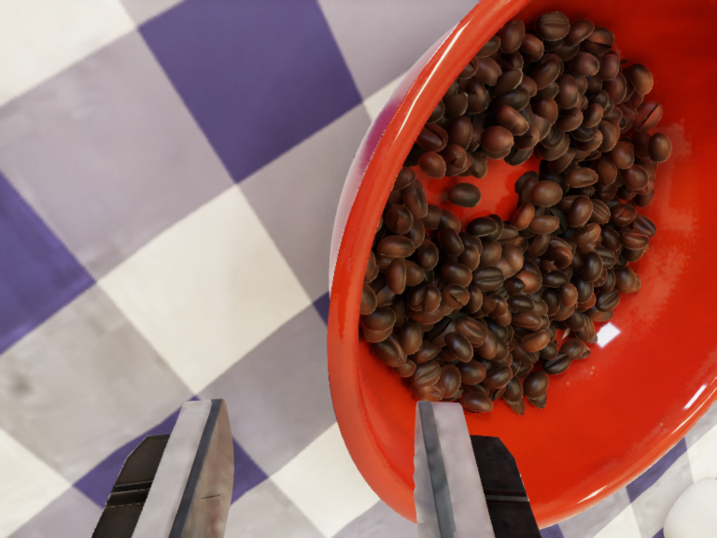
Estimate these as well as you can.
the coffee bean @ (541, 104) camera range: 0.177 metres
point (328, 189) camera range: 0.178 metres
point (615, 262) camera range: 0.221 metres
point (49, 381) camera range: 0.162 metres
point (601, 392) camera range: 0.222 metres
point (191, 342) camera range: 0.176 metres
